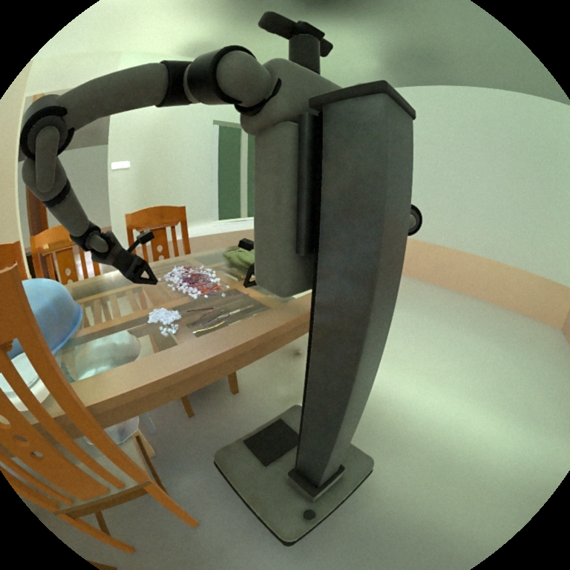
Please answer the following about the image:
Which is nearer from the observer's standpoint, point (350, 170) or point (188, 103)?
point (350, 170)

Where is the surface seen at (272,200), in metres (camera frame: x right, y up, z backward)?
(-0.019, 0.128, -0.336)

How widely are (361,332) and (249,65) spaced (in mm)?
396

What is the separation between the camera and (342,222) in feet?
0.957

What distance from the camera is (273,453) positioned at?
73.1 centimetres

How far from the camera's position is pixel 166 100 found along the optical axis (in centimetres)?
25.4

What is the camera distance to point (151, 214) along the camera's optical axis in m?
1.079

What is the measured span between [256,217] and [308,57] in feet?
1.044

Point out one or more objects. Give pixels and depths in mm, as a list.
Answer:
- chair (124, 478): 364 mm

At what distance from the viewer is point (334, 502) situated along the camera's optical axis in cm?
53.9

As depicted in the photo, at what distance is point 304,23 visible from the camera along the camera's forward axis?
23.0 cm

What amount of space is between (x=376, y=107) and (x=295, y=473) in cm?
91.0

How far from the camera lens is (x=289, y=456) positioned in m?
0.722

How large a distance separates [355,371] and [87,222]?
1.920ft

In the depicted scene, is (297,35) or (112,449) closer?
(297,35)

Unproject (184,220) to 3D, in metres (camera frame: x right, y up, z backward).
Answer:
(-0.574, 0.370, -1.218)

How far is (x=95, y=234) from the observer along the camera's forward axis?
1.270ft
